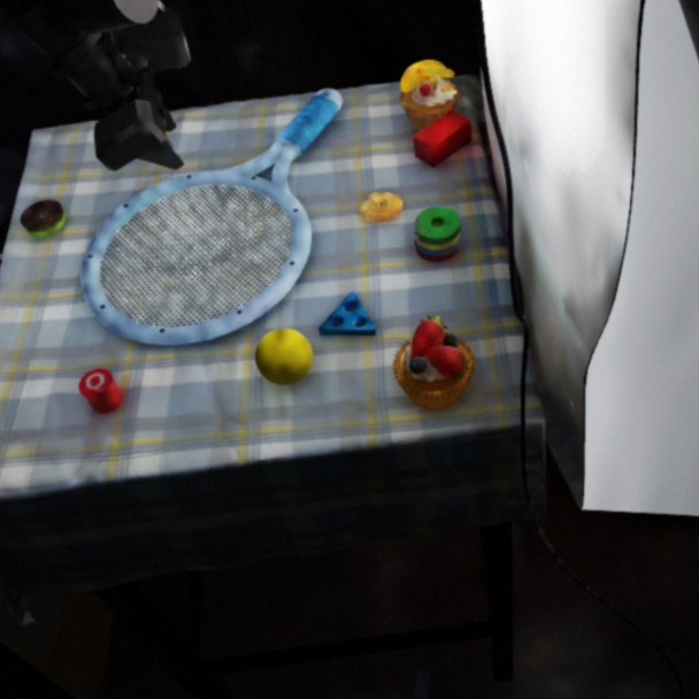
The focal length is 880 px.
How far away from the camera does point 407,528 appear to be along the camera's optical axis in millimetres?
853

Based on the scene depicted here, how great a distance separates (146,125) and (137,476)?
0.993 feet

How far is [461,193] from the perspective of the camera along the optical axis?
35.67 inches

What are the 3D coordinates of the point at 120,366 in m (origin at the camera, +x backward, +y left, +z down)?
(-0.831, 0.209, 0.015)

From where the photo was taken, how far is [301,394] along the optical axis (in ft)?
2.564

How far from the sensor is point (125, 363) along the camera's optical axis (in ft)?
2.726

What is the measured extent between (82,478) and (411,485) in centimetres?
28.0

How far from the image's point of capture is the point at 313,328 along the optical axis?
82.5cm

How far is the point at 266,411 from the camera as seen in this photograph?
2.548ft

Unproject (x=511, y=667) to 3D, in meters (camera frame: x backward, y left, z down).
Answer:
(-1.313, -0.241, 0.473)

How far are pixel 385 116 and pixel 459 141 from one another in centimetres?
10.8

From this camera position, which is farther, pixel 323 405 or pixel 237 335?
pixel 237 335

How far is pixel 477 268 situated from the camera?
840mm

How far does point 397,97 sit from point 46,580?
63.5 cm

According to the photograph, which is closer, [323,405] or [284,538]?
[323,405]

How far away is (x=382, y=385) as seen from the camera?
0.774 m

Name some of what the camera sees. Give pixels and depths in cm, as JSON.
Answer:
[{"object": "cupcake", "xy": [436, 381], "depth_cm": 71.8}, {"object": "red rectangular block", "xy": [447, 128], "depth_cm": 92.8}, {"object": "blue racket", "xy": [327, 107], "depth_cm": 99.1}, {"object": "yellow ball", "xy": [278, 365], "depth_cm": 75.7}]
